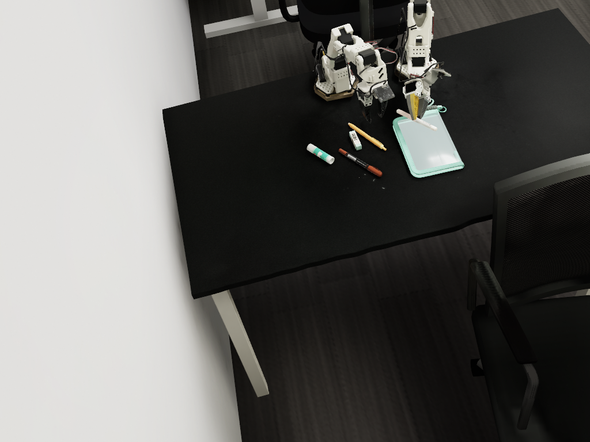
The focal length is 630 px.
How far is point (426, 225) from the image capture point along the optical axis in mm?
1480

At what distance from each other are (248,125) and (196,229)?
369mm

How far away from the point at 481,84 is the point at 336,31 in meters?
0.465

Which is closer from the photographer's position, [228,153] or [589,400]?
[589,400]

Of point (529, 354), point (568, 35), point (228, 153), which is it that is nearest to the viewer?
point (529, 354)

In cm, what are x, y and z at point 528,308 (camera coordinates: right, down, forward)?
(60.6, 22.6, 164.4)

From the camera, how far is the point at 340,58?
5.453 ft

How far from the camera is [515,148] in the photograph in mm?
1592

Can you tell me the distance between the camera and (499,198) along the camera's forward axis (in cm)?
132.1

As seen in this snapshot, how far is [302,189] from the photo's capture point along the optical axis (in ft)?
5.251

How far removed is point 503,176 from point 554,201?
6.78 inches

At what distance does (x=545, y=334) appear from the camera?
5.234 ft

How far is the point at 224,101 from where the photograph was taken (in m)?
1.839

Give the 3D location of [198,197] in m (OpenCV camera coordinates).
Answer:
(-0.248, -0.061, 1.628)

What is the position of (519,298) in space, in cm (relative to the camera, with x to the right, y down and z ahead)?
(57.7, 19.9, 162.7)

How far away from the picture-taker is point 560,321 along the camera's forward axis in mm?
1611

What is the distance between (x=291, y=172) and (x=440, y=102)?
458mm

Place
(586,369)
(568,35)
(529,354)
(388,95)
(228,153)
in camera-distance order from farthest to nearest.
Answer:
(568,35) > (228,153) > (586,369) > (388,95) > (529,354)

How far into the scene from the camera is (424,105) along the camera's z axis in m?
1.615

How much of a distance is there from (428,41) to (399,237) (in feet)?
1.717

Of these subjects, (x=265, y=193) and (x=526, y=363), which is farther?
(x=265, y=193)

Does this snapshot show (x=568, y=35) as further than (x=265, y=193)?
Yes

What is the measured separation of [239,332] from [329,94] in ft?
2.302
